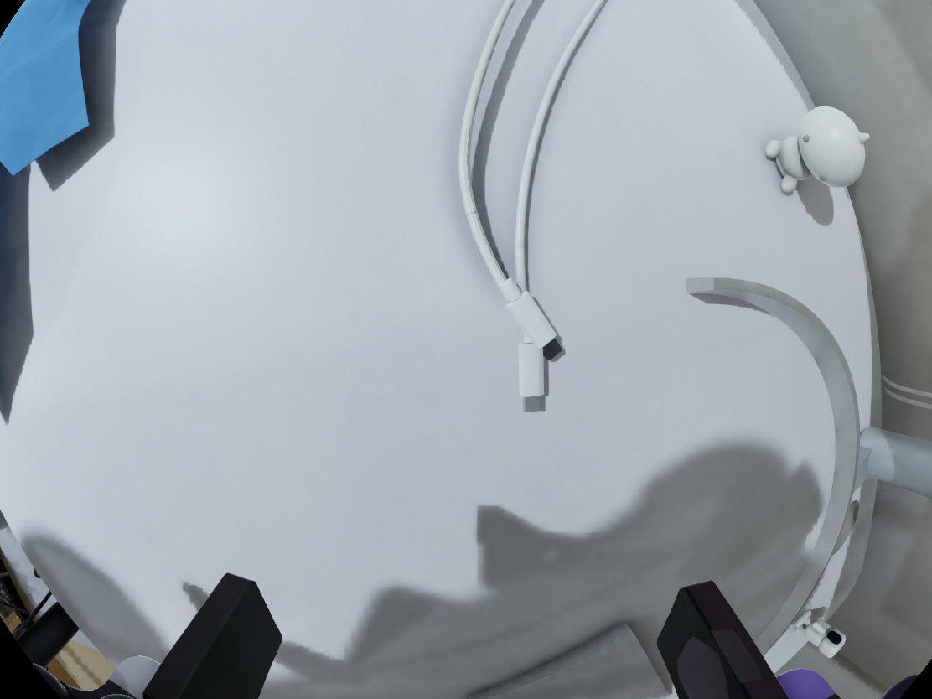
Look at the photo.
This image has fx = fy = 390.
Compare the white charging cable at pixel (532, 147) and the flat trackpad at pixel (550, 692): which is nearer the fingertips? white charging cable
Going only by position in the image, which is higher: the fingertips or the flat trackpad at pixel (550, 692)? the fingertips
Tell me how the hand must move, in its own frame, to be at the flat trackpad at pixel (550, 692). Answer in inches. right 1.9; down 7.4; forward 2.7
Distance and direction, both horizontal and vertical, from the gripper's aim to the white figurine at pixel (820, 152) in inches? right 7.6; up 5.8
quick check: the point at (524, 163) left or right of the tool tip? right
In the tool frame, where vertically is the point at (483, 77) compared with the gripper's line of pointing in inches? up 6.0
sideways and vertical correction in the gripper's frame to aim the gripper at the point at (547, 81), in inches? right 1.4; up 6.4
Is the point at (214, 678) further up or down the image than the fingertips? down
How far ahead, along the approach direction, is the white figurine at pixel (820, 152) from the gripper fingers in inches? 3.6
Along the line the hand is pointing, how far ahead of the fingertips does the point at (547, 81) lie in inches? 4.2
